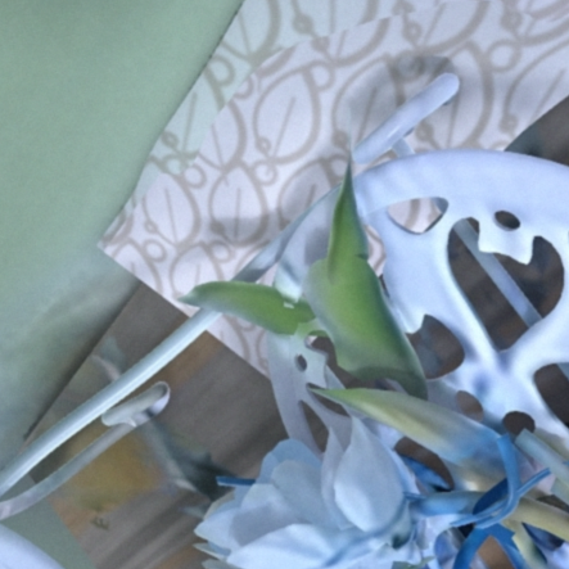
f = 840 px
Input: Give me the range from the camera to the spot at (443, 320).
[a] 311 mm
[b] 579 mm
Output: [a]
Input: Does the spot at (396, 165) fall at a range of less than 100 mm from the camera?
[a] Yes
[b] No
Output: [b]
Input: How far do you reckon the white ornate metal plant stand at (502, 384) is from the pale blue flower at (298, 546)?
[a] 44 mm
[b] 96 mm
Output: [b]
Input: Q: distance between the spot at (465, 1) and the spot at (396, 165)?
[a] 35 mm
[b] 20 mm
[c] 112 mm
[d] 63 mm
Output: [d]
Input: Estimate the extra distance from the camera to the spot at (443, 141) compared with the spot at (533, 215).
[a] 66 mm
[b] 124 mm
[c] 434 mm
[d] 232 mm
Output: [a]
